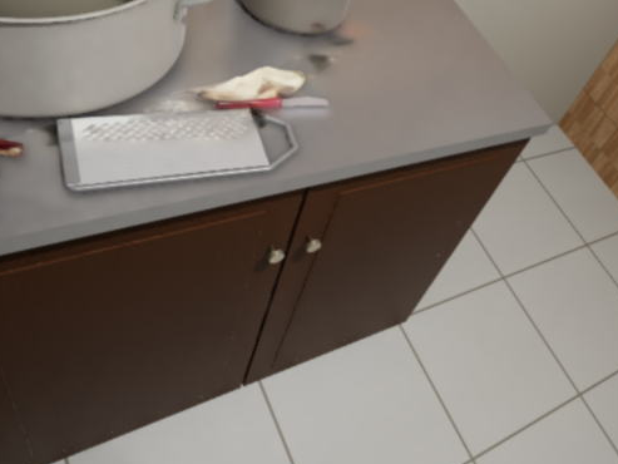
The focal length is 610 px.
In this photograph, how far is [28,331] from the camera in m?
0.912

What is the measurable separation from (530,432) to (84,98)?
134.4 centimetres

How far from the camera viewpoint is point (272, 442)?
4.789ft

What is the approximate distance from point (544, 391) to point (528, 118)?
94.3 cm

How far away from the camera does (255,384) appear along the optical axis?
5.008ft

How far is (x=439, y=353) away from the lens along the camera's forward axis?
5.426 ft

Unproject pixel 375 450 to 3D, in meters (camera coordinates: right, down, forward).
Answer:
(0.166, 0.511, 1.483)

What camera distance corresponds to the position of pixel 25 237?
2.370 ft

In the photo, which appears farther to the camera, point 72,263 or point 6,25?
point 72,263

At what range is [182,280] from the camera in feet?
3.174

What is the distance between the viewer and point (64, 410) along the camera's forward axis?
1.175 m

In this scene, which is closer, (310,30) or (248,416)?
(310,30)

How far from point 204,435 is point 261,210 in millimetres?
735

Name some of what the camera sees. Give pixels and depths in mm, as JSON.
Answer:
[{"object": "off-white rag", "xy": [285, 80], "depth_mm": 911}, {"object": "metal grater", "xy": [125, 137], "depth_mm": 803}]

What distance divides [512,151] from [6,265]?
79.7 centimetres

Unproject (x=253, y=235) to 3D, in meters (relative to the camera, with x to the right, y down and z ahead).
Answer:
(-0.076, 0.002, 0.943)

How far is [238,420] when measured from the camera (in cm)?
147.5

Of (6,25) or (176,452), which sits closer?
(6,25)
